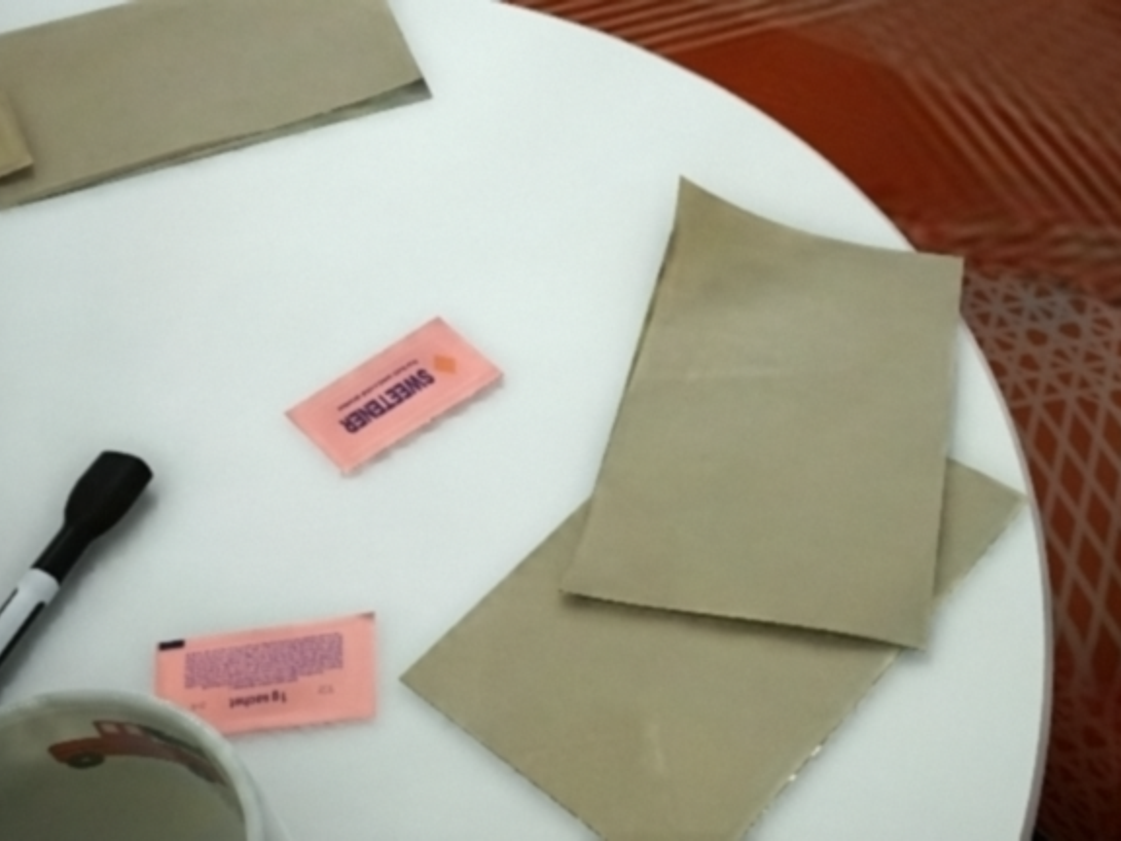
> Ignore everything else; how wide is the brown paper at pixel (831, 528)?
About 107 millimetres.
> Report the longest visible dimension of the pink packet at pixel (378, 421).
About 62 millimetres.
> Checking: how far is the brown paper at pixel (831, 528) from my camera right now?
About 527 millimetres.
